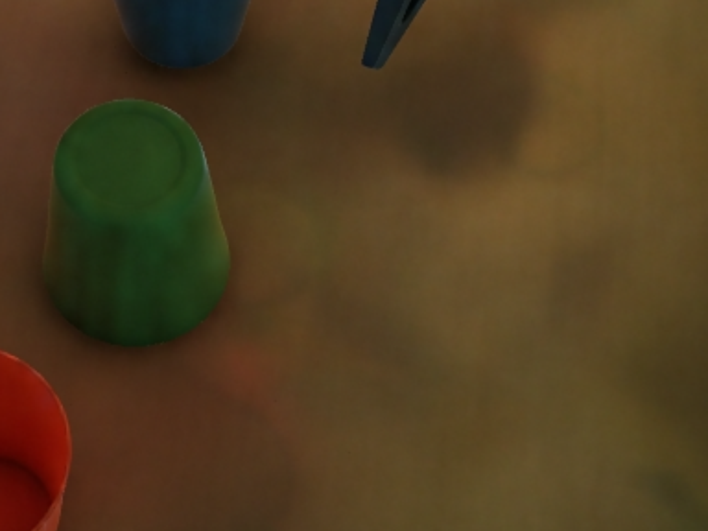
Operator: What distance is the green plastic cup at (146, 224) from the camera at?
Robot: about 0.463 metres
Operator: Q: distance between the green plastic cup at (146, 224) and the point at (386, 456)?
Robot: about 0.136 metres
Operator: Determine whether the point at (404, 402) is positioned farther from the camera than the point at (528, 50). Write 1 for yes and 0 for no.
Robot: 0
